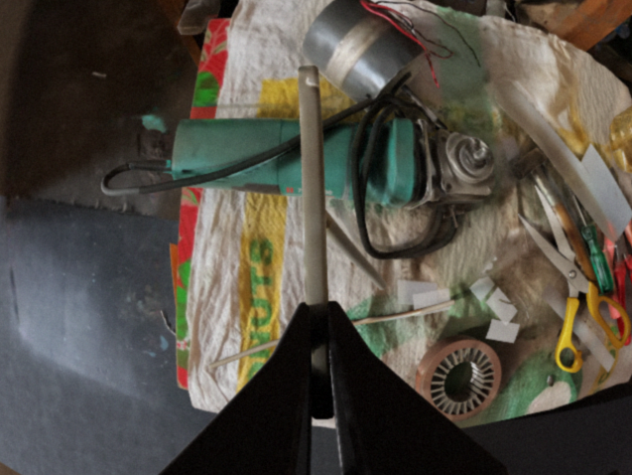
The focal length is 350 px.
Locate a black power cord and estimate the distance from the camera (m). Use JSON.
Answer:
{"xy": [447, 208], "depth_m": 0.325}

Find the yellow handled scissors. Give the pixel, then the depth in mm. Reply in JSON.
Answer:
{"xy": [568, 263], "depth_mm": 330}

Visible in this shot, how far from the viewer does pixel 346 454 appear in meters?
0.08

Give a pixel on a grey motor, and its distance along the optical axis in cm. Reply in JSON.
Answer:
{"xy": [354, 70], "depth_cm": 27.6}

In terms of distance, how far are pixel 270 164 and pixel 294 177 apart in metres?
0.02

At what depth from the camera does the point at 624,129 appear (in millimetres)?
322

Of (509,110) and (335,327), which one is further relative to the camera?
(509,110)

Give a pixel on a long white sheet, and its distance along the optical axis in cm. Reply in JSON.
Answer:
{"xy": [596, 182], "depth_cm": 34.4}

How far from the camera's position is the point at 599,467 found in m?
0.38

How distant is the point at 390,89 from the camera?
0.974 ft

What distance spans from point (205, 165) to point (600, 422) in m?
0.69

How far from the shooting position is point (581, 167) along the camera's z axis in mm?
345

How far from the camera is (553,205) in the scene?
337 mm

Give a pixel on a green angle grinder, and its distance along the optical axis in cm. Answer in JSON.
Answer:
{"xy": [409, 159], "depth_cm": 27.8}

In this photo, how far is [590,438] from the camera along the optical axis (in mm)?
386

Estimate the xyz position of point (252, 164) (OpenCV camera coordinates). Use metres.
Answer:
(-0.051, -0.058, 0.270)

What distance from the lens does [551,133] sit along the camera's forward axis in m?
0.35

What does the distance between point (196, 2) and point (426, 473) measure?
19.95 inches

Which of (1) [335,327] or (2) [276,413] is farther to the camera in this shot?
(1) [335,327]

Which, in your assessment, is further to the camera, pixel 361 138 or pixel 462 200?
pixel 462 200

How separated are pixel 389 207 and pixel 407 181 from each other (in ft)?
0.14

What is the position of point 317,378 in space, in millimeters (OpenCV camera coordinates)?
(1, 41, 96)
